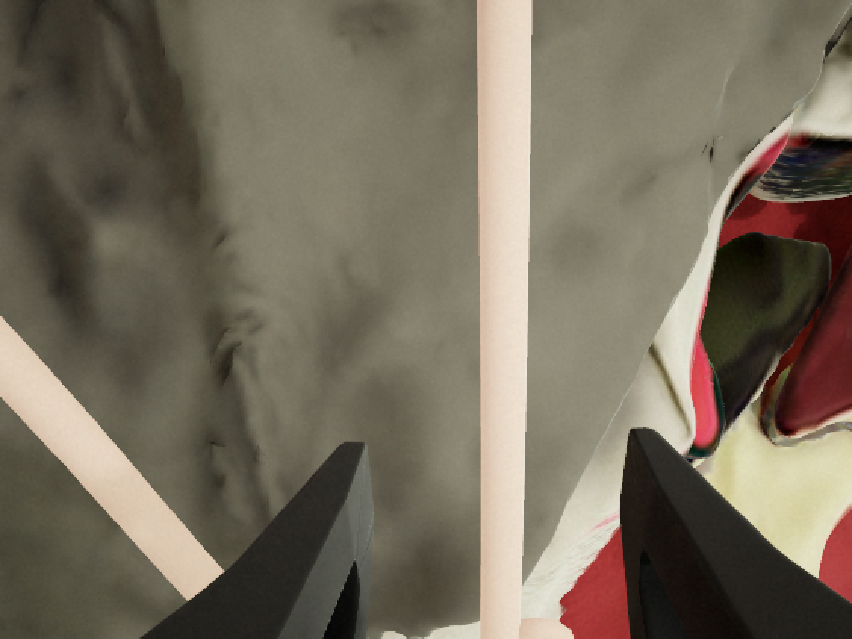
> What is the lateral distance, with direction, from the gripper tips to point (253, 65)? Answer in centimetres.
7 centimetres left
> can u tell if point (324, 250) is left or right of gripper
left
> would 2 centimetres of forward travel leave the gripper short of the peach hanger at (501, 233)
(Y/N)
Y
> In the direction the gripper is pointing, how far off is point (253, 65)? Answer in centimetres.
18 centimetres
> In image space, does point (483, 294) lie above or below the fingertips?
above
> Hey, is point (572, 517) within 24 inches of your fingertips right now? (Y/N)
Y
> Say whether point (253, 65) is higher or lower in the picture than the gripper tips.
higher
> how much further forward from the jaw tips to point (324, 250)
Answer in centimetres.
17 centimetres
